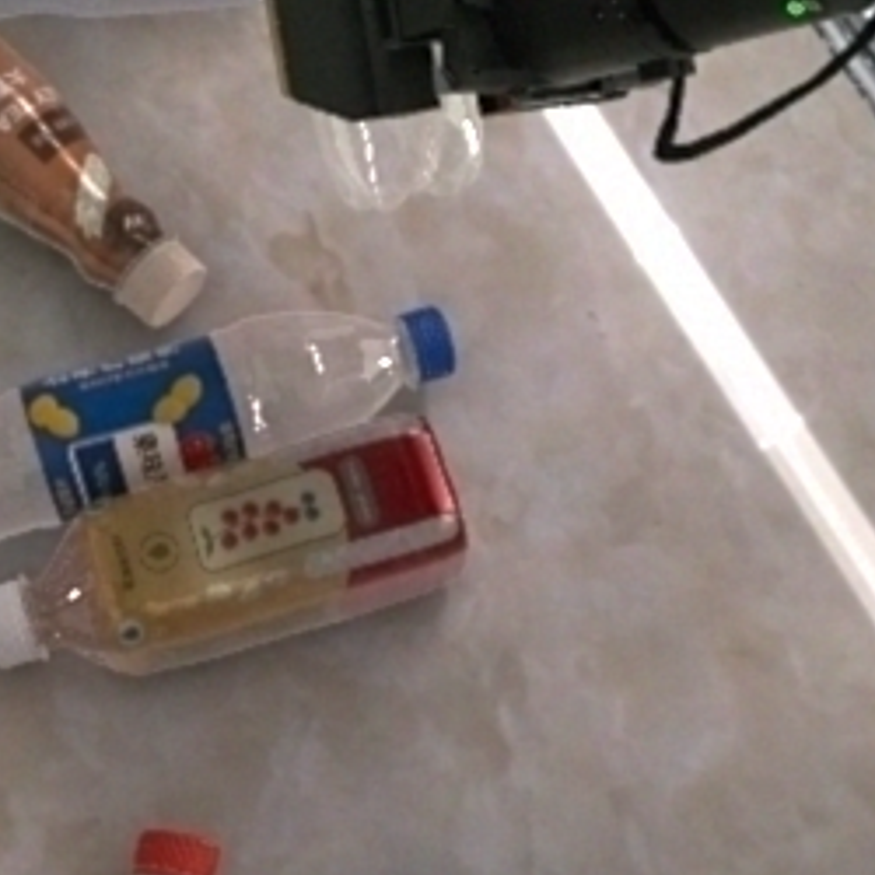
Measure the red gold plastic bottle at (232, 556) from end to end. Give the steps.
Actual size: about 16.9 cm
Opposite edges: (18, 621), (454, 490)
Apparent size = sqrt((454 - 18)^2 + (621 - 490)^2) = 455 px
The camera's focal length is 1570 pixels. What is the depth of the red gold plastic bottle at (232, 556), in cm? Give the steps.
Distance from the camera = focal length * actual size / apparent size = 1570 * 16.9 / 455 = 58.3 cm
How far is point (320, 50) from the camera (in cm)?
48.9
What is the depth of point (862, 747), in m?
0.63
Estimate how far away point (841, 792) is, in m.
0.62
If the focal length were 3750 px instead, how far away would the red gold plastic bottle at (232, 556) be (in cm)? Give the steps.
Distance from the camera = focal length * actual size / apparent size = 3750 * 16.9 / 455 = 139.3 cm
